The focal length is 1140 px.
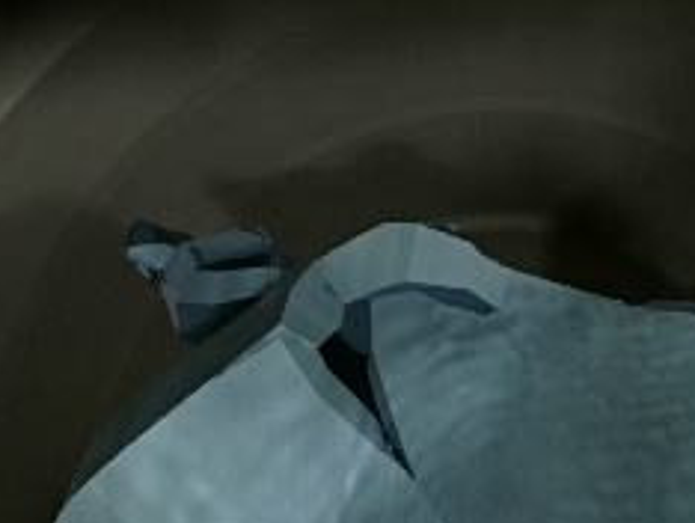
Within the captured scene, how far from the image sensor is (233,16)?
216mm

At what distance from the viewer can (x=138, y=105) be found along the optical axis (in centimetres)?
21.6

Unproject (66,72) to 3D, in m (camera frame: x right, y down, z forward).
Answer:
(-0.047, -0.032, 0.207)

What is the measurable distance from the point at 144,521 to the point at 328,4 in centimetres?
13.5

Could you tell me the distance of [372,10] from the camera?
0.221m

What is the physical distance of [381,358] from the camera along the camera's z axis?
0.366 ft

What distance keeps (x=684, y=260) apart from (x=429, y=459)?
17.2 centimetres

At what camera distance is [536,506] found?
0.331 ft

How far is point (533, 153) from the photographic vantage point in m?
0.255

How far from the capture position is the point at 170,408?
104mm

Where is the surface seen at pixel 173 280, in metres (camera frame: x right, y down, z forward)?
(-0.021, 0.003, 0.141)

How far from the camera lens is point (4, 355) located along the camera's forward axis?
0.680 ft

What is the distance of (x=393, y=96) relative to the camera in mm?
239

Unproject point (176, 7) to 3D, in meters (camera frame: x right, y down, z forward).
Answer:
(-0.030, -0.045, 0.211)
